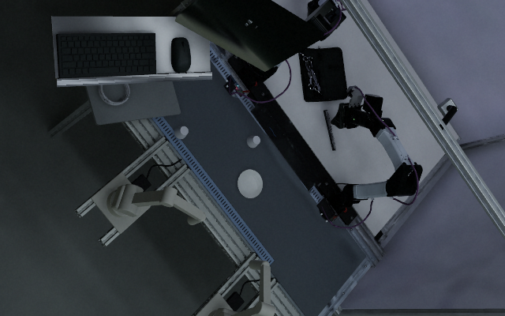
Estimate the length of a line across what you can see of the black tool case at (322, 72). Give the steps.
Physical size ≈ 22.7 cm
Edge pixels: (320, 47), (326, 101)
Apparent size = √((326 − 320)² + (101 − 47)²) = 54 px
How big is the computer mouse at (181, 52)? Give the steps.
Physical size ≈ 10.7 cm
Edge pixels: (181, 37), (181, 72)
Apparent size = 72 − 37 = 35 px
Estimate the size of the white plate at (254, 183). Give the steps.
Physical size ≈ 10.9 cm
Edge pixels: (250, 169), (250, 198)
Apparent size = 198 − 169 = 29 px
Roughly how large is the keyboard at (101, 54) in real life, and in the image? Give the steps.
Physical size ≈ 29.6 cm
Edge pixels: (57, 56), (156, 53)
Apparent size = √((156 − 57)² + (56 − 53)²) = 99 px
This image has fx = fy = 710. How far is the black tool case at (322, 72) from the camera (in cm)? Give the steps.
Depth = focal length × physical size ÷ apparent size = 710 × 22.7 ÷ 54 = 298.5 cm
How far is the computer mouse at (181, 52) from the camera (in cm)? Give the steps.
Depth = focal length × physical size ÷ apparent size = 710 × 10.7 ÷ 35 = 217.1 cm
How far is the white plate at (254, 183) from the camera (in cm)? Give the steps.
Depth = focal length × physical size ÷ apparent size = 710 × 10.9 ÷ 29 = 266.9 cm
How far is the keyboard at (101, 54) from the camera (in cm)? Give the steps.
Depth = focal length × physical size ÷ apparent size = 710 × 29.6 ÷ 99 = 212.3 cm
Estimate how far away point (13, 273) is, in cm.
290.3
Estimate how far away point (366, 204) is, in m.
2.94
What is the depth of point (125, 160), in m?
3.24
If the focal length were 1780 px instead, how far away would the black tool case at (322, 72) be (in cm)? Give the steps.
Depth = focal length × physical size ÷ apparent size = 1780 × 22.7 ÷ 54 = 748.3 cm
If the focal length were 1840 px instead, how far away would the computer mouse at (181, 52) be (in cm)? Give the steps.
Depth = focal length × physical size ÷ apparent size = 1840 × 10.7 ÷ 35 = 562.5 cm
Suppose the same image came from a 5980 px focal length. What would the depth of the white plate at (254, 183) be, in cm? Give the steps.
Depth = focal length × physical size ÷ apparent size = 5980 × 10.9 ÷ 29 = 2247.7 cm
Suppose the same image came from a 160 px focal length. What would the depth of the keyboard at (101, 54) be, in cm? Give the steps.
Depth = focal length × physical size ÷ apparent size = 160 × 29.6 ÷ 99 = 47.8 cm
